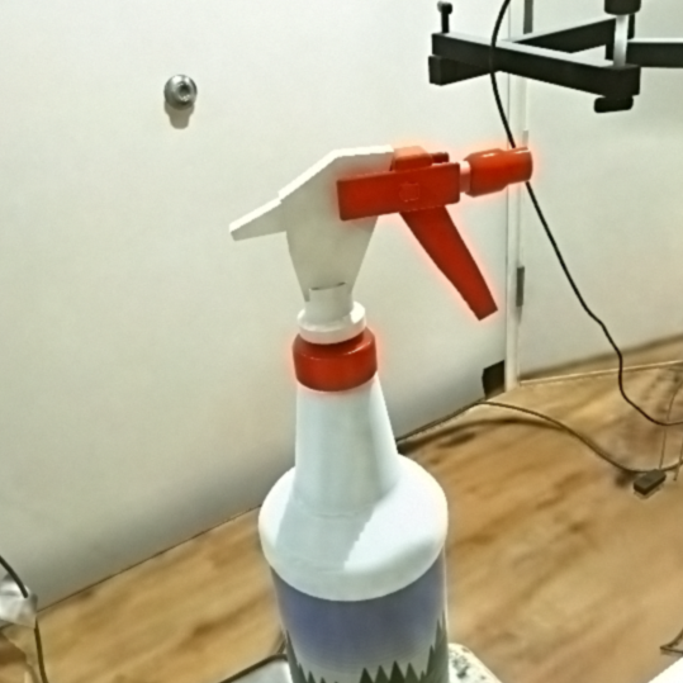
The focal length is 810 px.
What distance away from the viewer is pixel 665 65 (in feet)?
2.72

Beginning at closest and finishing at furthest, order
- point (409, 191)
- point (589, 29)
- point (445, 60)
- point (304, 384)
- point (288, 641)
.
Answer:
point (409, 191) → point (304, 384) → point (288, 641) → point (445, 60) → point (589, 29)

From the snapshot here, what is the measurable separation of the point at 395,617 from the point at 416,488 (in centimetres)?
5.5

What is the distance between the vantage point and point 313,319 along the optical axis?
1.001ft

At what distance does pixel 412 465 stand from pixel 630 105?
0.35 meters

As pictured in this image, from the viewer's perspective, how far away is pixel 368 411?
0.32 m

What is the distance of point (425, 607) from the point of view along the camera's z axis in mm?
350

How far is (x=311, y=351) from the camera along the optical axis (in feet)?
1.01

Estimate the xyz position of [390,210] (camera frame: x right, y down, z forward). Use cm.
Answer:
(1.7, -4.6, 28.6)

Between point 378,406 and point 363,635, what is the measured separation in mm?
101

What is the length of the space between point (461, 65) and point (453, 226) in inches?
20.41

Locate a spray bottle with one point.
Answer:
(337, 563)

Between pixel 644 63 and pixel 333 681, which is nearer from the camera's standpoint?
pixel 333 681

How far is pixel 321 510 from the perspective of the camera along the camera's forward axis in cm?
33.2

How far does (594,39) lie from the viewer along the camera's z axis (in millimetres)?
827

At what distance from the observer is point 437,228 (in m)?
0.30

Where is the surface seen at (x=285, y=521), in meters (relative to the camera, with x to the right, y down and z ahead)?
(-0.024, 0.076, 0.341)

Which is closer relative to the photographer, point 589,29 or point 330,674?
point 330,674
